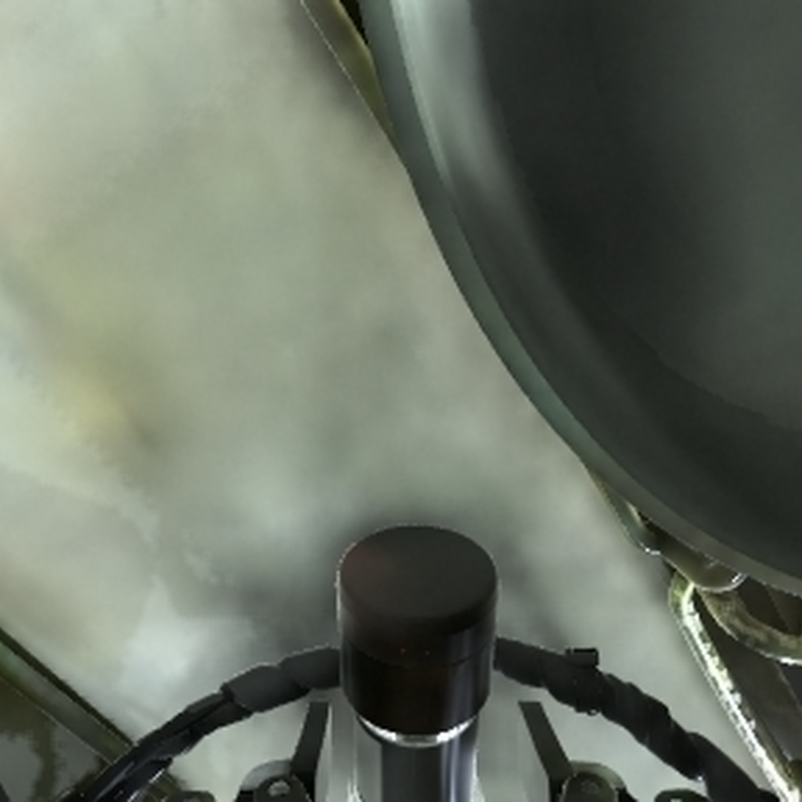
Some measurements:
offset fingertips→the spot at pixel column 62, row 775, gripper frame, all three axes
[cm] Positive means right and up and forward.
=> (-13.5, -3.9, +3.3)
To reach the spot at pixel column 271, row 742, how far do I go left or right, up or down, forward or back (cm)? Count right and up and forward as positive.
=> (-5.0, -1.0, +0.7)
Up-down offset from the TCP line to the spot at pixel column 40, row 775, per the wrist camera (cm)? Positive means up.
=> -3.9
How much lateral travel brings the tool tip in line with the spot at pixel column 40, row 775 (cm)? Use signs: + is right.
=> -14.2
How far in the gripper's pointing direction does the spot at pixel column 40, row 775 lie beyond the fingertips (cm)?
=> 3.2
